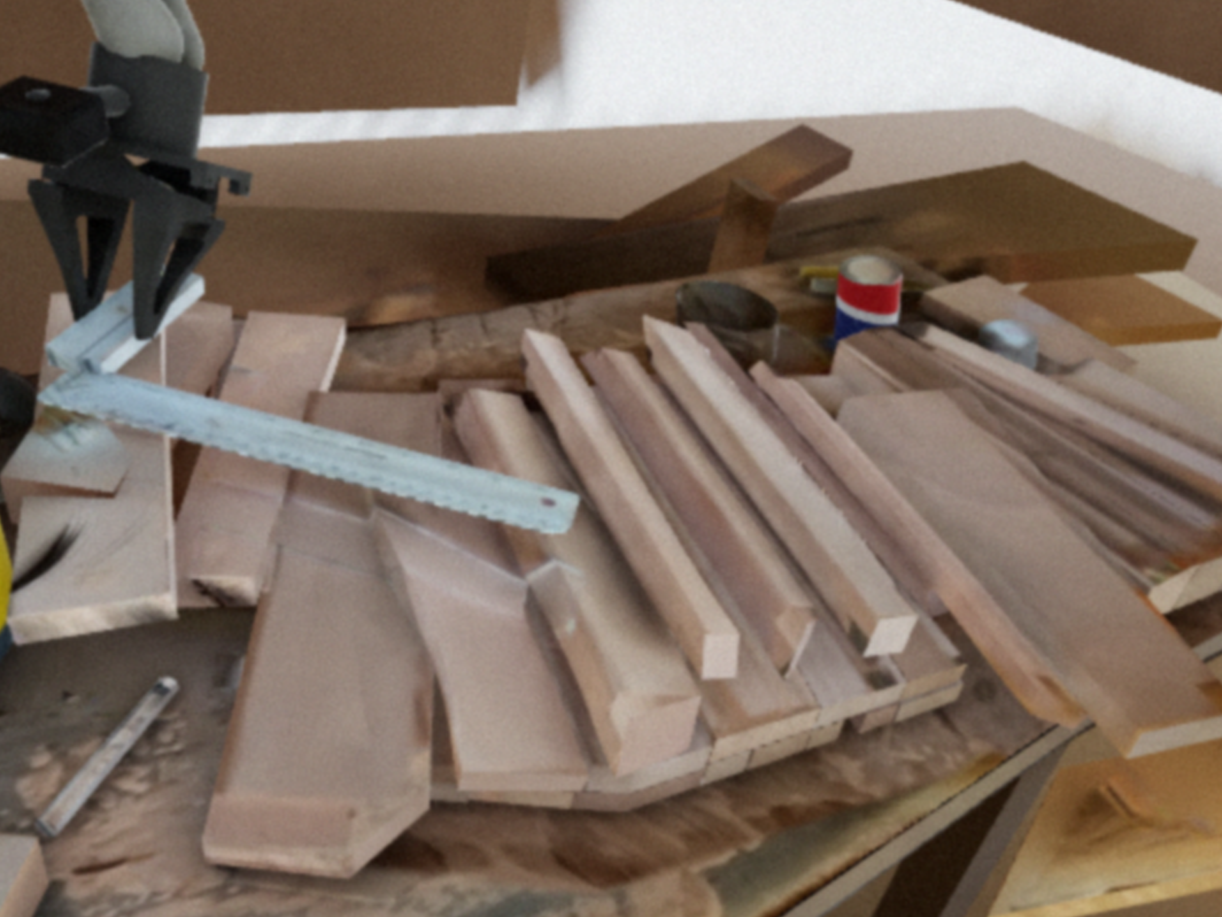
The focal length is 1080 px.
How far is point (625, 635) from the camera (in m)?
0.55
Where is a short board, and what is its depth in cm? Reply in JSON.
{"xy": [325, 605], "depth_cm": 55.3}
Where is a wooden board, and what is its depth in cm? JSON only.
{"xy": [51, 467], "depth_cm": 55.9}
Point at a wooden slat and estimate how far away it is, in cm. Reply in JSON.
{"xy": [529, 734], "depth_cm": 50.5}
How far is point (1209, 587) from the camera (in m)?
0.78
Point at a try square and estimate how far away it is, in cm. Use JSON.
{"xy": [90, 345], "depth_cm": 57.4}
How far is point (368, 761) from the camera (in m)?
0.49
